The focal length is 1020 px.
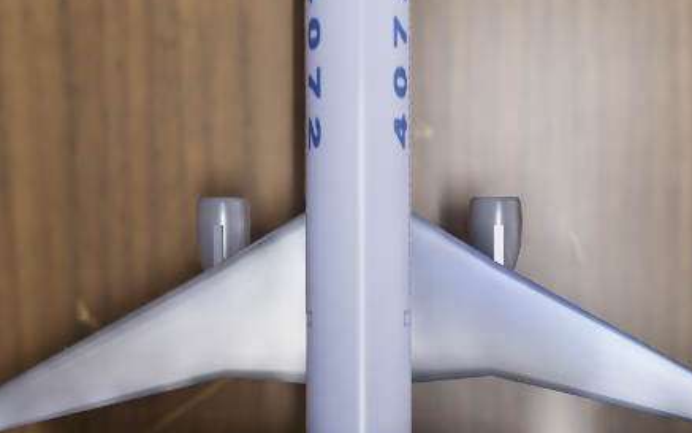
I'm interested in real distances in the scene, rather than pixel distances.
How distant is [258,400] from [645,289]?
77 millimetres

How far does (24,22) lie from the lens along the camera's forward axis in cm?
19.7

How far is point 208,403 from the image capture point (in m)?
0.198

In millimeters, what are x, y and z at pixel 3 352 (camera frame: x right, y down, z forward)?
(-66, 26, 199)

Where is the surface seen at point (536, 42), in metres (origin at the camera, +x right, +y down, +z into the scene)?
(0.036, -0.033, 0.194)

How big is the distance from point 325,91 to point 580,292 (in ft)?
0.233

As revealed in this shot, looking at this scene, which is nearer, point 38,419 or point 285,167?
point 38,419

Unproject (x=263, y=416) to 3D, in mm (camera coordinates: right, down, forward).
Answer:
(-16, 39, 198)

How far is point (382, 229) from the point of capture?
0.504ft

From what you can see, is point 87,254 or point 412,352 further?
point 87,254

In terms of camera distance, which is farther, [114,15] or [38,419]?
[114,15]

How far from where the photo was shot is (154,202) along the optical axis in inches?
7.76

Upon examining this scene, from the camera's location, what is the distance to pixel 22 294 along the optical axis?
0.652 feet

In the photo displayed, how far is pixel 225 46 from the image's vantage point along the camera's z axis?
19.6 centimetres

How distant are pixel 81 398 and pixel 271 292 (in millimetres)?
34

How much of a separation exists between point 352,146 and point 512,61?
2.15 inches

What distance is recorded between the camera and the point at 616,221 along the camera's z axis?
0.194m

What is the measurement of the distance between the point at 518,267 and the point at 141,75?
0.081 m

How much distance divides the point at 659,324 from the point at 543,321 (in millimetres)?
44

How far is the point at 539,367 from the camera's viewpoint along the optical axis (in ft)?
0.531

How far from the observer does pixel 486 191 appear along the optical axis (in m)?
0.195
